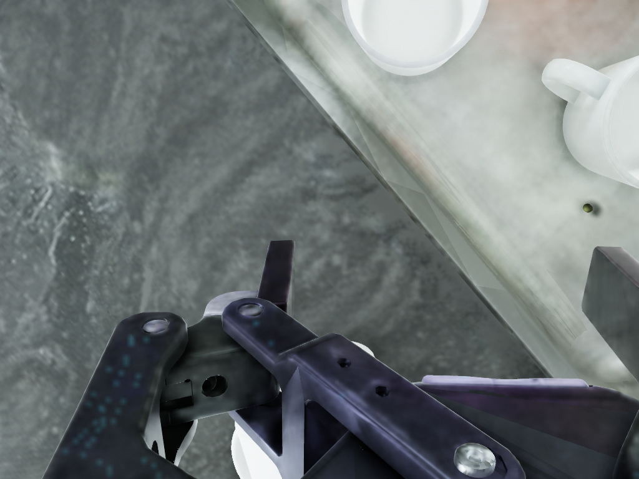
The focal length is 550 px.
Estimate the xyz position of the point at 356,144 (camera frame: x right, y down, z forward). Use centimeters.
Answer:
(1.8, -4.6, 26.9)

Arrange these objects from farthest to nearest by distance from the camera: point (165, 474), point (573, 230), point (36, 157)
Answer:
1. point (573, 230)
2. point (36, 157)
3. point (165, 474)

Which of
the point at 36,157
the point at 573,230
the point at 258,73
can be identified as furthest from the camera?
the point at 573,230

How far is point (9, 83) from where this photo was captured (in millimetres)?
279

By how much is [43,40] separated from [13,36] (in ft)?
0.053

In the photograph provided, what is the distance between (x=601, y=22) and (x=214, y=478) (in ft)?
1.233

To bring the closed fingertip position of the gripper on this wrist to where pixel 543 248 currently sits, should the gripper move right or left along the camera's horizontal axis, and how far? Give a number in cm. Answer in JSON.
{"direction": "right", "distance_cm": 12.7}

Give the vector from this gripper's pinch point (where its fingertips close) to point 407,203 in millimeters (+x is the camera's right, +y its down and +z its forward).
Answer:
(9, -23, 104)

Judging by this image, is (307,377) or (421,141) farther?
(421,141)

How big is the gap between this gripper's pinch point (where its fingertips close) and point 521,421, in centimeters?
8.6

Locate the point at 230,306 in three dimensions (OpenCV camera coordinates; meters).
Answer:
(-0.019, 0.014, 0.116)

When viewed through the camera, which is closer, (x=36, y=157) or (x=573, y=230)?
(x=36, y=157)

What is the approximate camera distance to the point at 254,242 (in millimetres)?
278

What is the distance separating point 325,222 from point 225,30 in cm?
10.2

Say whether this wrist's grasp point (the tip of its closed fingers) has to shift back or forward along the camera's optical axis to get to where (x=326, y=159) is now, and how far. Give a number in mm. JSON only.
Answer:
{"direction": "forward", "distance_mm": 93}

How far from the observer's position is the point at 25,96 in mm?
279

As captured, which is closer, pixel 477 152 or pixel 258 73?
pixel 258 73

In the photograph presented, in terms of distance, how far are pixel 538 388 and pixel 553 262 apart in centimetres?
33.0

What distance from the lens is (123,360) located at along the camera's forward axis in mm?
98

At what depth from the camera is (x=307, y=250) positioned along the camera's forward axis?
10.81 inches

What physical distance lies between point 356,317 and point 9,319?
193 mm

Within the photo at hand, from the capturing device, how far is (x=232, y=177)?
0.894 feet

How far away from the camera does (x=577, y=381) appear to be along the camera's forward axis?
0.099 m

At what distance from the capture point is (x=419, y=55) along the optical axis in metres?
0.379

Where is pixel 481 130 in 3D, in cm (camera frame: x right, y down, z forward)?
(11.4, -7.7, 38.9)

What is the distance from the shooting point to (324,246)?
273mm
